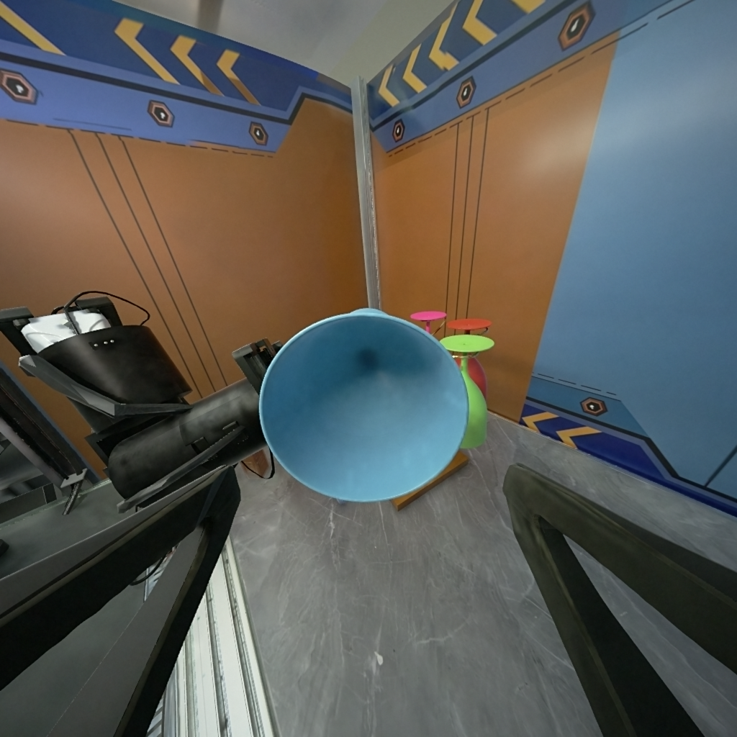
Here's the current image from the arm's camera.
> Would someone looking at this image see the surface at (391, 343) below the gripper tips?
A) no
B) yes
A
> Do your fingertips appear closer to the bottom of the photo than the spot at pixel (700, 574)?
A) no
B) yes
A
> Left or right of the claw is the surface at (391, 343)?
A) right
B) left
A
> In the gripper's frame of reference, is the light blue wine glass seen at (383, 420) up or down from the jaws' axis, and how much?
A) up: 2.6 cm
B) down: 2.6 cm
B
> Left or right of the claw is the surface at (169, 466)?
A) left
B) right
A
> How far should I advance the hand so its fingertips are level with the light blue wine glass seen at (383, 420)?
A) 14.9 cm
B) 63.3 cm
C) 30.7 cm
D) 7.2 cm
D
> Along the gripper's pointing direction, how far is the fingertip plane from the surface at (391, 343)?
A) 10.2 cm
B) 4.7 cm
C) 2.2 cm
A
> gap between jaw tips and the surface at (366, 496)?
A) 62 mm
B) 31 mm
B
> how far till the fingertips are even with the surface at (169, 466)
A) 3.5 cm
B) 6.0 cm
B
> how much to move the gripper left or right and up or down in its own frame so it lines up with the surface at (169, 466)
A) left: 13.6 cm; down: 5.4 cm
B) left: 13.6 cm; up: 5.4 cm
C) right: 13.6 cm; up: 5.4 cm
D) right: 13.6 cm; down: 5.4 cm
A
